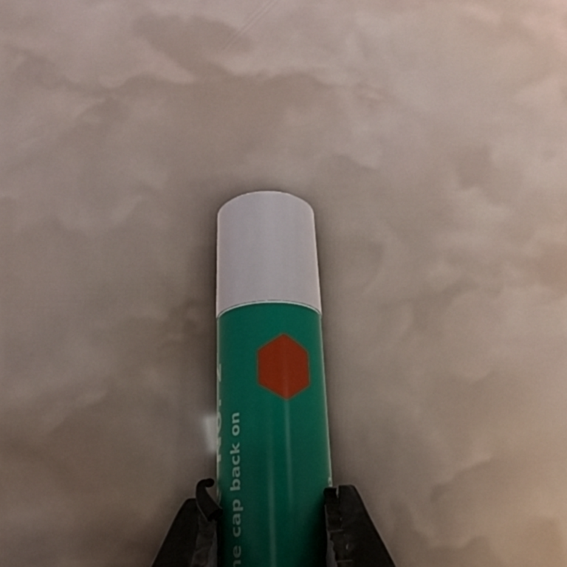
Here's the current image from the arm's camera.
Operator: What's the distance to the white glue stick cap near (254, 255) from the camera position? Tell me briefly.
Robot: 10 cm or so.
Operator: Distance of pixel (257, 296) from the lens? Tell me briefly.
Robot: Close to 10 cm.
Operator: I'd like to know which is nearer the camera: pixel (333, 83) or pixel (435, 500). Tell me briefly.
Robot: pixel (435, 500)
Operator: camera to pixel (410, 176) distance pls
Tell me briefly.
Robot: It's about 13 cm away.
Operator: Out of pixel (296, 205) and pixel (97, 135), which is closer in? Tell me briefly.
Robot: Pixel (296, 205) is nearer the lens.
